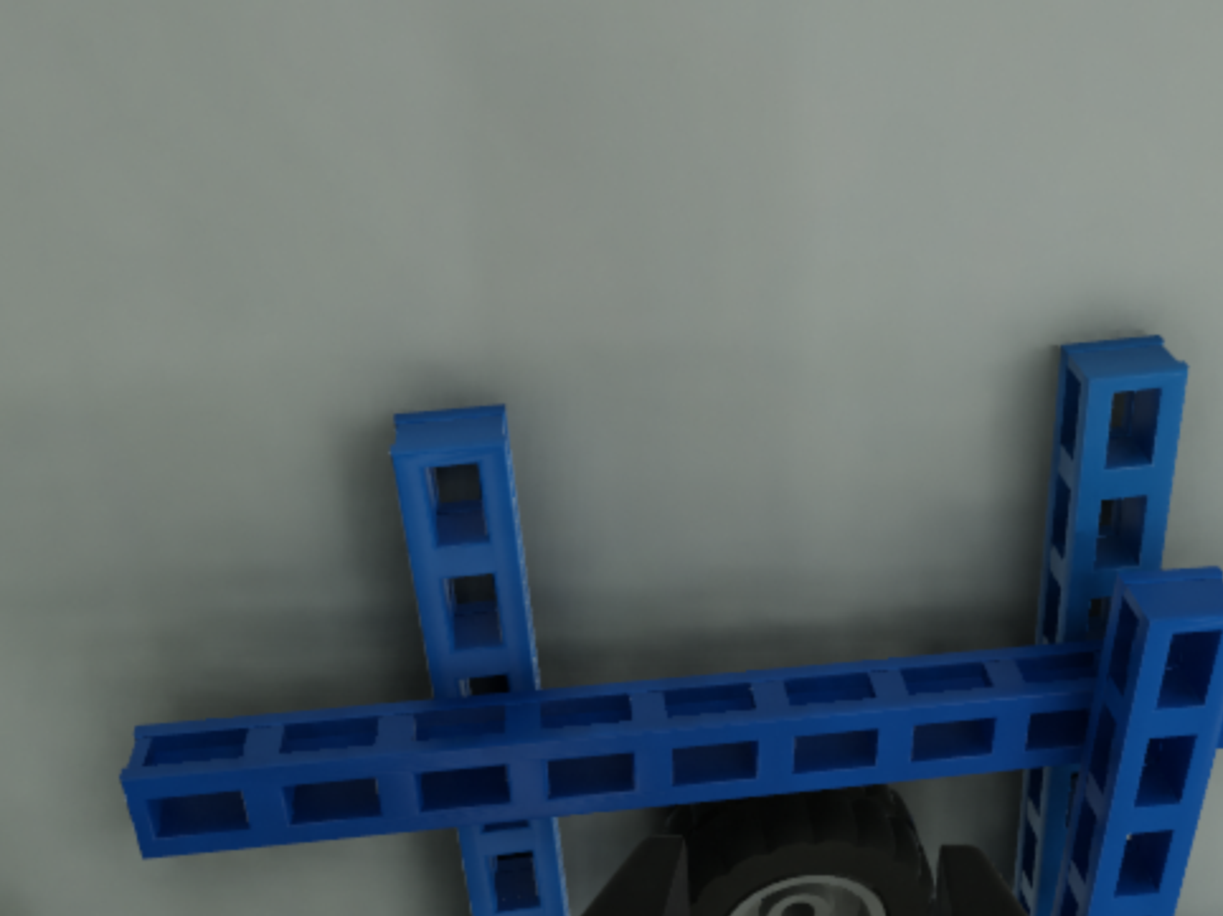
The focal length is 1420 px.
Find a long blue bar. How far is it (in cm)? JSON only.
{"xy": [450, 643], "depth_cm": 13.2}
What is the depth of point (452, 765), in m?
0.128
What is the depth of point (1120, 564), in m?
0.140
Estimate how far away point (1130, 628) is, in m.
0.130
